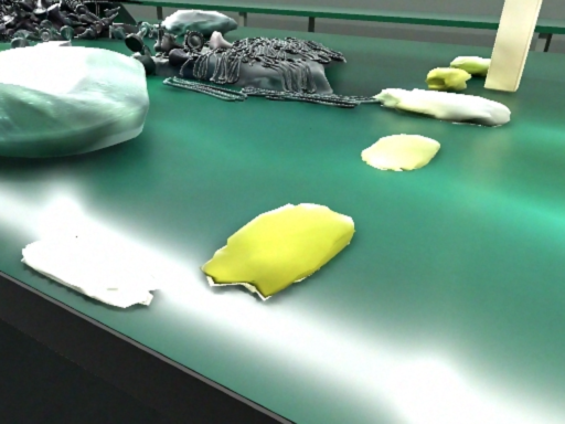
**The flat yellow scrap located at x=315, y=236 further away than the white scrap located at x=92, y=273? (Y/N)**
Y

**Which of point x=161, y=336 and point x=324, y=120 is at the front, depth-wise?**
Point x=161, y=336

**How far away from the viewer does point x=563, y=214 sit (mm)?**
Approximately 257 mm

**Estimate how far from the lens point x=217, y=43 is. Give it in mm.**
Approximately 655 mm

**Determine whether point x=230, y=155 is located at a distance greater than 200 mm from the camera. (Y/N)**
Y

**Say which is more distant from the camera: point x=141, y=87 or point x=398, y=162.**
Point x=141, y=87

**What's the straight distance from point x=217, y=43 over to the flat yellow scrap located at x=315, y=236 (mm)?**
Approximately 528 mm

